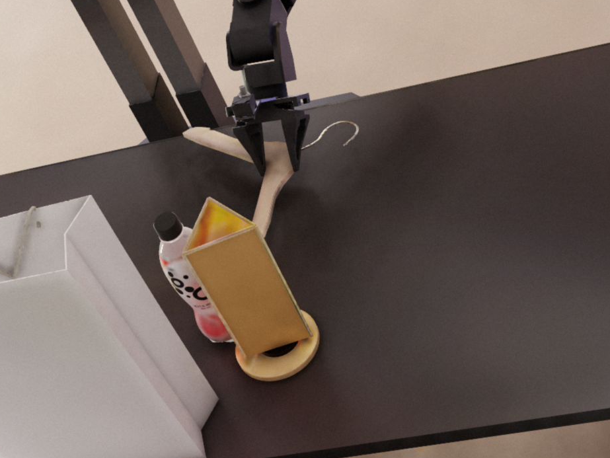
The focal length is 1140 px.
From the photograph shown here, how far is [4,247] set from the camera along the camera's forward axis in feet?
3.892

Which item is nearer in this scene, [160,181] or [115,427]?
[115,427]

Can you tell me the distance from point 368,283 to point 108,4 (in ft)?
2.729

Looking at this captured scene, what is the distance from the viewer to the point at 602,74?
1.541m

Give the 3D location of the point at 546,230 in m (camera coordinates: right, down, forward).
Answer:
(0.294, 0.002, 1.387)

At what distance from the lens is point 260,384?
1.368 metres

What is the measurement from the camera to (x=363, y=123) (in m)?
1.630

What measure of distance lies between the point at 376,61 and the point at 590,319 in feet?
5.798

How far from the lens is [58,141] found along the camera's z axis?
3.170 meters

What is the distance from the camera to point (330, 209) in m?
1.533

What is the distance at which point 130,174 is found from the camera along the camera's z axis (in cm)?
172.4

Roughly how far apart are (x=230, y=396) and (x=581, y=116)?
58.8 cm

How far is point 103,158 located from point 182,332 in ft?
1.380

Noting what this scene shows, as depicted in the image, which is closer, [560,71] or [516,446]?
[560,71]

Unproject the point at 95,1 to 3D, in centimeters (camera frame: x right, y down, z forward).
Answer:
(-35.7, -38.7, 193.5)

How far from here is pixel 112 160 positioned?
1762 mm

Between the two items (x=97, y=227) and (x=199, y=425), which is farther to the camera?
(x=199, y=425)
